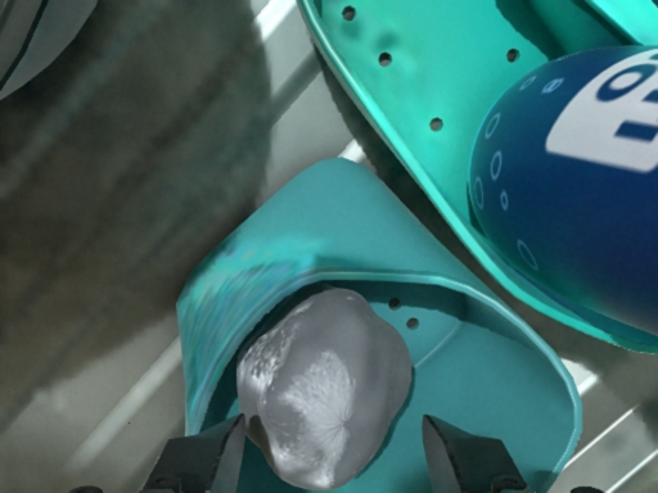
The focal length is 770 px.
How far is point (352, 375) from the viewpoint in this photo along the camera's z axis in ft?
0.64

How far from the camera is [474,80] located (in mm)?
241

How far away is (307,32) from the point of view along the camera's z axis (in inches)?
9.14

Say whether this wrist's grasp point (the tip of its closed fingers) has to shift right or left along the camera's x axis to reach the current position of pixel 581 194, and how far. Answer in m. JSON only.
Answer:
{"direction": "right", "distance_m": 0.053}

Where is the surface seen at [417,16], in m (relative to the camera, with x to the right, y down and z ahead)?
(0.027, -0.070, 0.233)

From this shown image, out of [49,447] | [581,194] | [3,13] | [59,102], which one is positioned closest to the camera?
[3,13]

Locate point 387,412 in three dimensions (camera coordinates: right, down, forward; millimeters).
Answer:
(16, 44, 206)

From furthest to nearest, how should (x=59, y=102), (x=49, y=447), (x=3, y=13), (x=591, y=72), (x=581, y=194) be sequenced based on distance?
1. (x=49, y=447)
2. (x=59, y=102)
3. (x=591, y=72)
4. (x=581, y=194)
5. (x=3, y=13)

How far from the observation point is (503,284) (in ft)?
0.64

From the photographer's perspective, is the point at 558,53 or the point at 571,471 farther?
the point at 571,471

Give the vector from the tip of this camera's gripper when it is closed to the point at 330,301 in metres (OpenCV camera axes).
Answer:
(-0.001, -0.032, 0.014)

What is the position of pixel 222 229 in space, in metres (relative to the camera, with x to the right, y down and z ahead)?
(-0.034, -0.005, 0.245)

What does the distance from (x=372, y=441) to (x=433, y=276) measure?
4.6 cm

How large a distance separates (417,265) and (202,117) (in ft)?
0.26

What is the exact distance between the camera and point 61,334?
0.24 m

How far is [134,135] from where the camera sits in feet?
0.77

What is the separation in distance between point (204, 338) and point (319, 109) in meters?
0.08

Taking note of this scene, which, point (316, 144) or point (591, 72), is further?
point (316, 144)

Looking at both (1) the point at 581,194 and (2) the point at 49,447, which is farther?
(2) the point at 49,447

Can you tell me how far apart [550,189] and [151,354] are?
0.461 ft

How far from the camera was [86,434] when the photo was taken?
0.837ft

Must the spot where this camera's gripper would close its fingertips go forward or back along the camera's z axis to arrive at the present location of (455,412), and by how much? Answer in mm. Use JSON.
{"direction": "forward", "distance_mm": 31}

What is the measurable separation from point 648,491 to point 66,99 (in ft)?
0.74

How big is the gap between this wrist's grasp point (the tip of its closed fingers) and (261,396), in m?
0.02

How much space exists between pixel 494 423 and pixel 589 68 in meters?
0.10

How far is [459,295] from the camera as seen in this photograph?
0.26 metres

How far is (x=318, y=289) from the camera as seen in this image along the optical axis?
22.9cm
